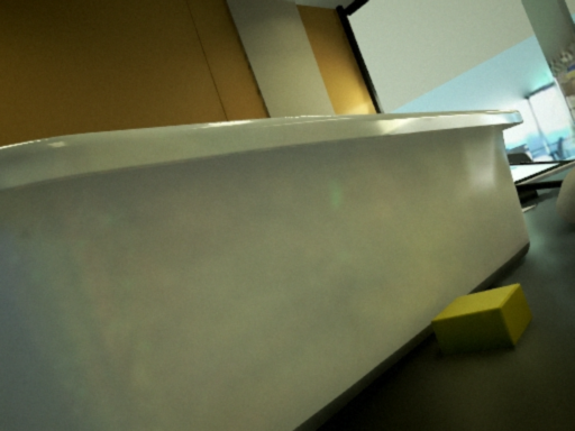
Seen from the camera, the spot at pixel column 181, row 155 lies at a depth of 11.6 centimeters.
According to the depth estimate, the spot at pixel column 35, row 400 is 12.1 centimeters from the camera.
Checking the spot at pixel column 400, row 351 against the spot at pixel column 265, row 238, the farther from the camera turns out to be the spot at pixel column 400, row 351.
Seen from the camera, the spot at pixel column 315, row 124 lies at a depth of 15.4 centimeters.
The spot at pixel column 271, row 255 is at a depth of 14.6 centimeters.
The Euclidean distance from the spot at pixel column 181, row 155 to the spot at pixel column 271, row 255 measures 4.5 centimeters.
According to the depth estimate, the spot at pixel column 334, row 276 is 16.5 centimeters from the camera.
